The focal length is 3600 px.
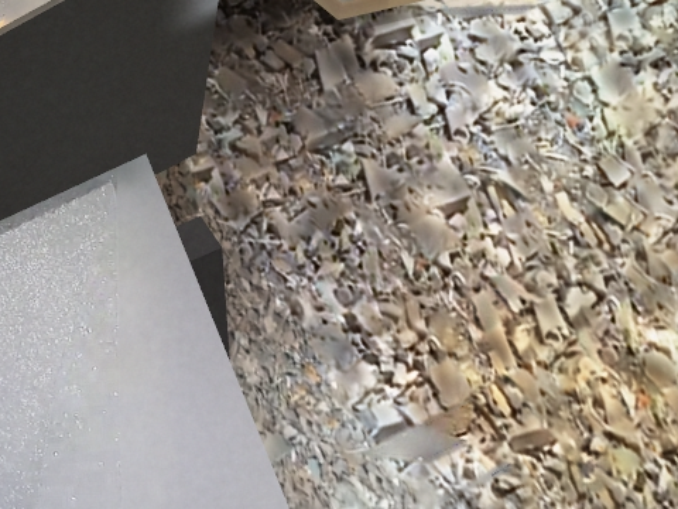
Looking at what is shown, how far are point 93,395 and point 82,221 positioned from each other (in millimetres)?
227

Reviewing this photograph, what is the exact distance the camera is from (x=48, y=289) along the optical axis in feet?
14.633

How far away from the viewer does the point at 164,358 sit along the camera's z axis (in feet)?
14.559

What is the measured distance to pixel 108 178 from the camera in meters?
4.510

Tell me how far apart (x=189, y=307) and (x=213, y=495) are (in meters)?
0.242

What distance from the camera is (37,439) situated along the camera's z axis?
4399 millimetres

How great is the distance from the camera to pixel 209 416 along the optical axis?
4.416 meters

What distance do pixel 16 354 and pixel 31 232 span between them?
159mm

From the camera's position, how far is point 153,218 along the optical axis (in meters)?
4.495

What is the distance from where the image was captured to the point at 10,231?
448.2cm

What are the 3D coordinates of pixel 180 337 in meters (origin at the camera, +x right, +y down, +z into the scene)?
(-0.197, 0.102, 4.447)

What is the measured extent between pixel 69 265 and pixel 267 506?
0.395 meters

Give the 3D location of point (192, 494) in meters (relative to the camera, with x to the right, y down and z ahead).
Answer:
(-0.178, 0.292, 4.384)

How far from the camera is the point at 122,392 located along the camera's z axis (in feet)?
14.508

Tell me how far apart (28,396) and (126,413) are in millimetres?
122

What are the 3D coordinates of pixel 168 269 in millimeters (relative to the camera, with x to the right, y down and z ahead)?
(-212, 18, 4475)

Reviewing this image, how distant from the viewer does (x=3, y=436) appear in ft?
14.432

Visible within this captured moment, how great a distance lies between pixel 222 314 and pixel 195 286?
0.894 ft
